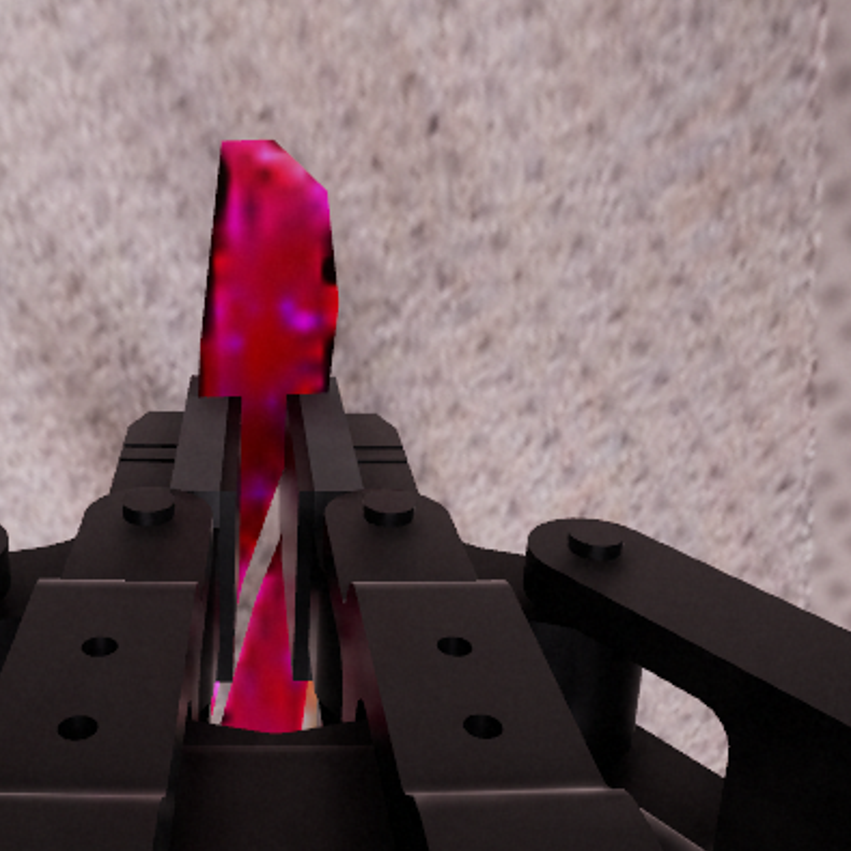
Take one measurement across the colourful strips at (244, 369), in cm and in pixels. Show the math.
True size ≈ 1.6 cm
Opposite edges: (198, 365), (329, 379)
Size in the image = √((329 - 198)² + (379 - 365)²) = 132 px
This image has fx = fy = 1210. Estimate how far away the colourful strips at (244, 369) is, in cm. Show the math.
Depth = focal length · true size / size in the image = 1210 · 1.6 / 132 = 14.7 cm
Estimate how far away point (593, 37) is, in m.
0.196
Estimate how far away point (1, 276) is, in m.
0.206
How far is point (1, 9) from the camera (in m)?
0.191
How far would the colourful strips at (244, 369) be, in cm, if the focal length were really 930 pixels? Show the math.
Depth = focal length · true size / size in the image = 930 · 1.6 / 132 = 11.3 cm
